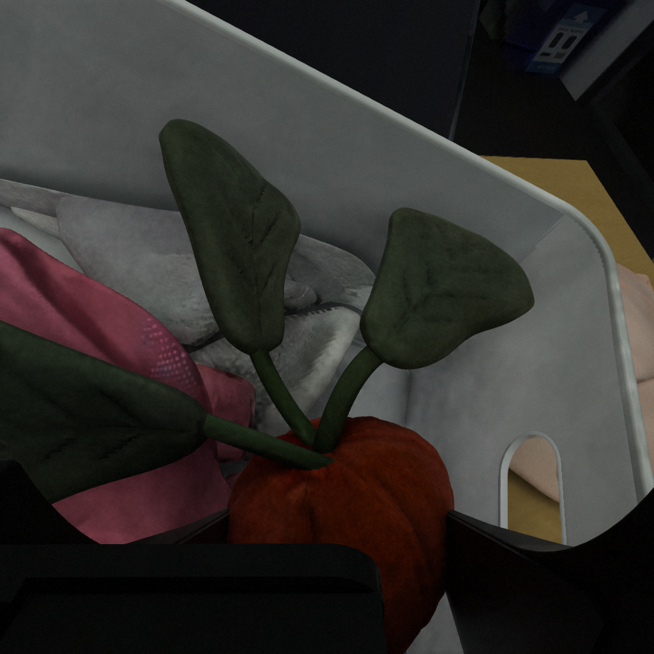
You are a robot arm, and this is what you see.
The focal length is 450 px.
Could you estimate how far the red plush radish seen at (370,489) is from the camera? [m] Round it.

0.13 metres

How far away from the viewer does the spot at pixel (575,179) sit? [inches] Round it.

22 inches

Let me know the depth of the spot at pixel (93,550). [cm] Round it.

4 centimetres

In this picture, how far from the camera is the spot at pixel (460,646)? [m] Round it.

0.19 metres

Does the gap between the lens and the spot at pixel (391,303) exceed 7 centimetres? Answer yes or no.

yes

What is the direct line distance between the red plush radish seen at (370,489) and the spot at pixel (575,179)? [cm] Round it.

57 centimetres

